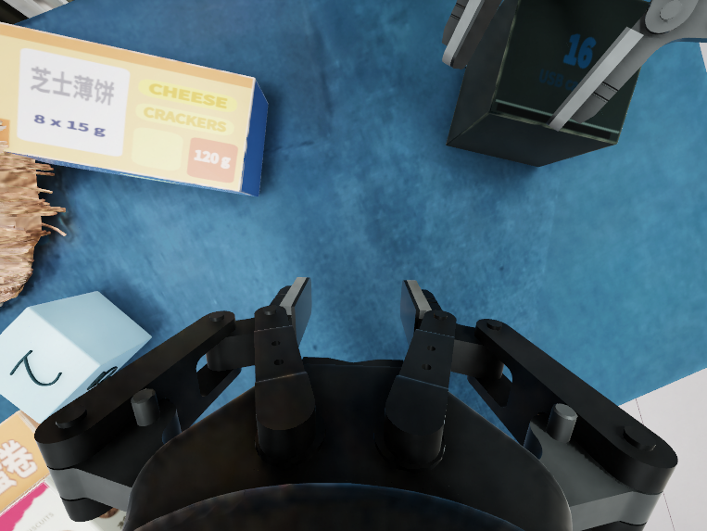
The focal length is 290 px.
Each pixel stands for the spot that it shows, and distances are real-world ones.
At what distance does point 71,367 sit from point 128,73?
0.783 ft

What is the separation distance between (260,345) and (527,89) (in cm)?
24.9

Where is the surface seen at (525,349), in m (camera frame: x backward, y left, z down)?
(-0.093, -0.055, 0.027)

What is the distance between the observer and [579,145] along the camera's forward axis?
0.772ft

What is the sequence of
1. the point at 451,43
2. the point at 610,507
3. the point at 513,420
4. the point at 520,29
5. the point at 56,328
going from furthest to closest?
the point at 56,328
the point at 520,29
the point at 451,43
the point at 513,420
the point at 610,507

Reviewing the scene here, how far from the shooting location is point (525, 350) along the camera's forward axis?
9.3cm

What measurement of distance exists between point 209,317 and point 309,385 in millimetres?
60

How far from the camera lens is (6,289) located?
10.66 inches

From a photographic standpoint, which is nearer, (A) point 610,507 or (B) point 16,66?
(A) point 610,507

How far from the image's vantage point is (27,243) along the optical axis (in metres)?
0.267

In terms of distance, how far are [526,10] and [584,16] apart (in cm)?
4.3

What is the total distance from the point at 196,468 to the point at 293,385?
2.3 cm

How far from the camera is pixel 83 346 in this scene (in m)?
0.236

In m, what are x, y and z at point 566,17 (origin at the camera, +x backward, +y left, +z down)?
(-0.210, -0.152, -0.178)

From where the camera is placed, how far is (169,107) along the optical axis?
0.237 meters

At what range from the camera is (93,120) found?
0.235 metres

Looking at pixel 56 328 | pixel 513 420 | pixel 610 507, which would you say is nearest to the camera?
pixel 610 507

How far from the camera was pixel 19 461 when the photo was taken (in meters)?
0.257

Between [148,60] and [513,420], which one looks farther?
[148,60]

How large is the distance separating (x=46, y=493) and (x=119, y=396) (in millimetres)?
260

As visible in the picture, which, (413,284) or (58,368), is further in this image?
(58,368)

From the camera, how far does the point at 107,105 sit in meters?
0.234

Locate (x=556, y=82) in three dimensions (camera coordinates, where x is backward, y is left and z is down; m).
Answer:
(-0.214, -0.147, -0.133)
